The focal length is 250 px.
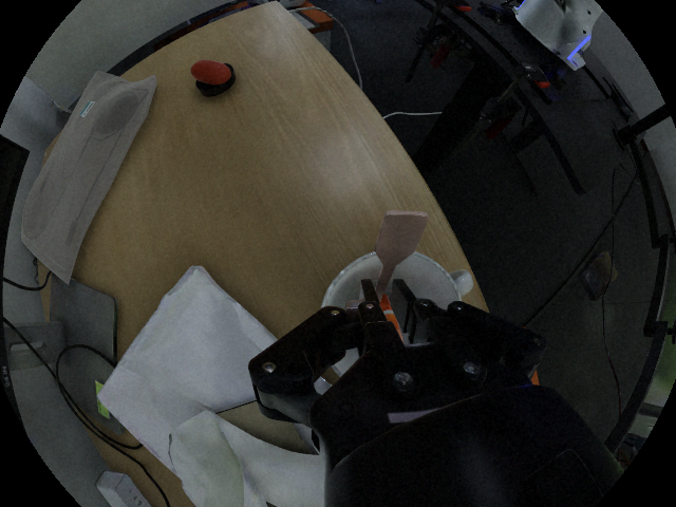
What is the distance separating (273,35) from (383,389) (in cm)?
54.2

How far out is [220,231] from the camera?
274 mm

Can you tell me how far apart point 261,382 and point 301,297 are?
0.633ft

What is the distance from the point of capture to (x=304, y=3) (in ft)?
1.80

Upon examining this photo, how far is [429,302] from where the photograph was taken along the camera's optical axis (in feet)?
0.42

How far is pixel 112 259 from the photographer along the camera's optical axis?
260 millimetres

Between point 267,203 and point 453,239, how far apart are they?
23.0 cm

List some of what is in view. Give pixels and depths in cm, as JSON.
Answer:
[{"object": "flat utensil", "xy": [410, 230], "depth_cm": 12.0}]

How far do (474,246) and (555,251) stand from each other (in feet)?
2.06

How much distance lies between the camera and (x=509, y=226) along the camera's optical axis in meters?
1.05

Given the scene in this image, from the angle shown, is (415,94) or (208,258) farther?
(415,94)

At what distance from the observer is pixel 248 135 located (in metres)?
0.29

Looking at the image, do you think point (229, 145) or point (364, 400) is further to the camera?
point (229, 145)

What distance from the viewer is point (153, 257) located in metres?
0.27

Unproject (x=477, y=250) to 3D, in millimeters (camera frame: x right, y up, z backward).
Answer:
(648, 12, -1027)

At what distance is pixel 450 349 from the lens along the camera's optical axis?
82mm

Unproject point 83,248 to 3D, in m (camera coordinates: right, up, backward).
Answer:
(-0.423, 0.008, -0.258)

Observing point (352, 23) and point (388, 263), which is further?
point (352, 23)
